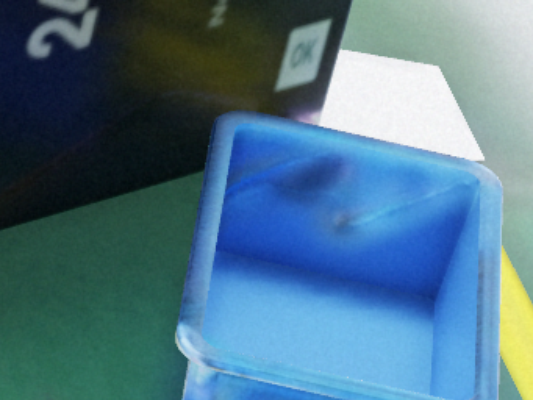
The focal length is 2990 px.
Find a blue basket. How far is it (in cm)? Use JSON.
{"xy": [404, 274], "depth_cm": 103.7}
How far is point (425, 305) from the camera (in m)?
1.037
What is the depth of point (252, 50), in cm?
105.5
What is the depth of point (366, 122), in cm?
112.8
